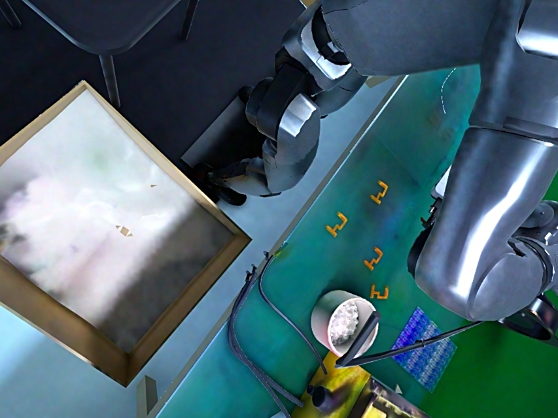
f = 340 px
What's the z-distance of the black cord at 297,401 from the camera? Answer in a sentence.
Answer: That's 48.2 centimetres.
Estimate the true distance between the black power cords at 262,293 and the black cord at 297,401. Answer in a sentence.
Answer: I'd say 16.7 centimetres.
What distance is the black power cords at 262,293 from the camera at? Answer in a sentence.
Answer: The depth is 45.9 centimetres.
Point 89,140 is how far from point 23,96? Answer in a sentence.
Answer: The distance is about 42.7 centimetres.
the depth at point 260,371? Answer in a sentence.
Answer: I'd estimate 46.5 centimetres.
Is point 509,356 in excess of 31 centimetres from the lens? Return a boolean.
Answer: True
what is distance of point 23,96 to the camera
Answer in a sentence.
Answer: It's roughly 99.6 centimetres from the lens.
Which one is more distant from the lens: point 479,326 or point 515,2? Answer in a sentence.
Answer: Point 479,326 is further away.
